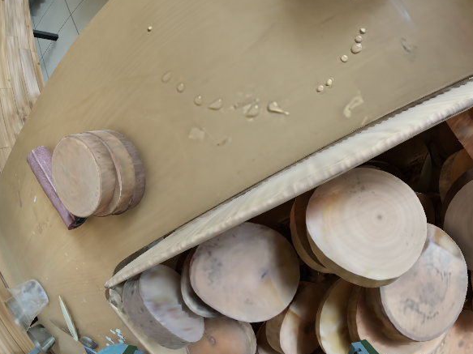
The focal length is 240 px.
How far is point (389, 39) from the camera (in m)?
0.112
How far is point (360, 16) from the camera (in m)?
0.113
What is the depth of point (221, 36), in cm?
14.7
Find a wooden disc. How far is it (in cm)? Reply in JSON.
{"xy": [236, 279], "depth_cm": 14.5}
